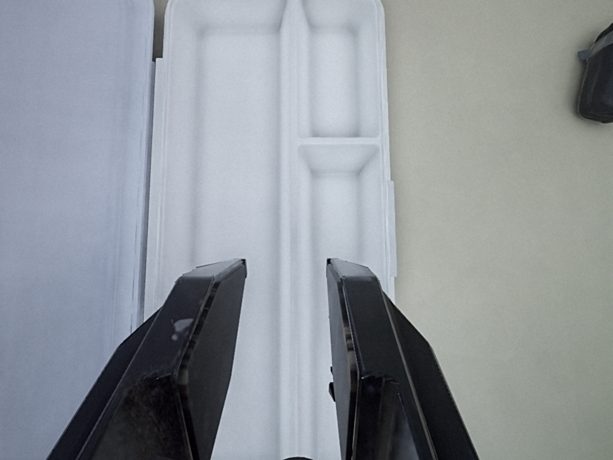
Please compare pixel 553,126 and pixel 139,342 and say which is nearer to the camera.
Pixel 139,342
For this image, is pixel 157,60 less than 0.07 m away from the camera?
No
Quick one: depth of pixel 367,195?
Around 0.146 m
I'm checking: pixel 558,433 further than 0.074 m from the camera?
Yes
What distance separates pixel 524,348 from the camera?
Around 0.149 m
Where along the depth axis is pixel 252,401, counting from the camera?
Around 0.143 m
